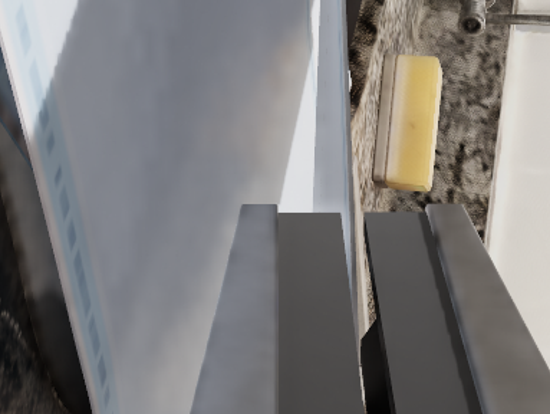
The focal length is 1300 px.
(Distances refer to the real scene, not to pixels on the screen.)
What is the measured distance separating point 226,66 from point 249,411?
0.722 feet

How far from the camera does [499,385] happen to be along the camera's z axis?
116mm

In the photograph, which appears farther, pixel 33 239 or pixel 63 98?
pixel 33 239

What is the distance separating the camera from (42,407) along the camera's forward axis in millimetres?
295

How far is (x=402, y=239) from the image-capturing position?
14.8cm

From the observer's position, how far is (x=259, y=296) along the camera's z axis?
0.434 ft

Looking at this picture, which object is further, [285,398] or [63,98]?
[63,98]

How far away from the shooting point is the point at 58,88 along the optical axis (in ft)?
0.656

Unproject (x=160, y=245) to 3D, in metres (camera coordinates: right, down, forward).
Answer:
(-0.025, 0.008, 0.280)

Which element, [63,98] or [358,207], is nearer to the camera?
[63,98]

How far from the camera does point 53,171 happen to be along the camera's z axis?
0.667ft

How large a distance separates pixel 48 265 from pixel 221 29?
0.073 m

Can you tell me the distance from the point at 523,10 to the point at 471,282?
2.905 feet

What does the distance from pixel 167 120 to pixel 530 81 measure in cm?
70.2

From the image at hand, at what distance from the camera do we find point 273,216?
152 mm

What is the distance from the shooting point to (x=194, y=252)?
1.062ft

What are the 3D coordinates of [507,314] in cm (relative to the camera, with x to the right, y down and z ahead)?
(2.3, 1.1, 12.9)
